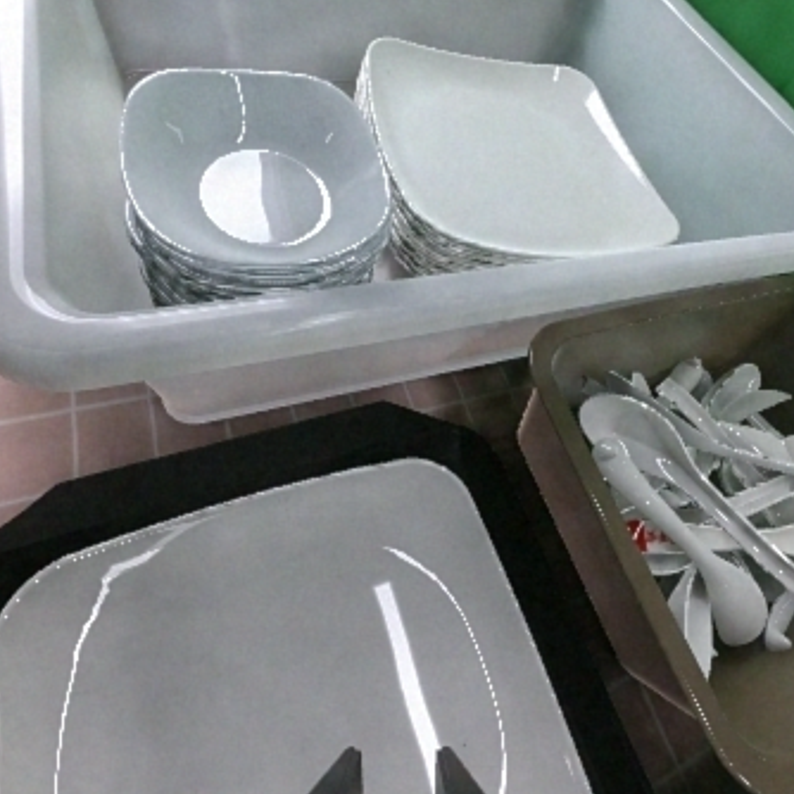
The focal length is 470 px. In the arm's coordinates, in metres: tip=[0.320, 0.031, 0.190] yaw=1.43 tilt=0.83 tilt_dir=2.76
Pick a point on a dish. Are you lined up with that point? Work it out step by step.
Dish: pixel (250, 205)
Where the gripper would land if lowered vertically: (315, 681)
Offset right in the image ~ -0.064 m
Offset up in the image ~ 0.221 m
Image right, in the arm's axes = (cos(yaw), sin(yaw)) = (cos(1.43), sin(1.43)) = (0.140, 0.990)
Image up, in the arm's axes = (-sin(yaw), cos(yaw)) = (-0.990, 0.140)
Move = offset right * image right + offset up * image up = -0.064 * (0.140, 0.990) + 0.221 * (-0.990, 0.140) = (-0.228, -0.032) m
Target = tip + move = (0.320, 0.031) + (-0.228, -0.032) = (0.092, -0.001) m
Distance to move = sqrt((-0.228)**2 + (-0.032)**2) = 0.230 m
Lined up (within 0.02 m)? 0.230 >= 0.02, so no
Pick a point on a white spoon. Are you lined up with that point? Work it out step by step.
White spoon: pixel (643, 436)
Where the gripper would land if lowered vertically: (315, 681)
Offset right in the image ~ 0.173 m
Offset up in the image ~ 0.122 m
Image right, in the arm's axes = (cos(yaw), sin(yaw)) = (cos(1.43), sin(1.43)) = (0.140, 0.990)
Image up, in the arm's axes = (-sin(yaw), cos(yaw)) = (-0.990, 0.140)
Move = offset right * image right + offset up * image up = 0.173 * (0.140, 0.990) + 0.122 * (-0.990, 0.140) = (-0.097, 0.188) m
Target = tip + move = (0.320, 0.031) + (-0.097, 0.188) = (0.223, 0.219) m
Distance to move = sqrt((-0.097)**2 + 0.188**2) = 0.212 m
Lined up (within 0.02 m)? 0.212 >= 0.02, so no
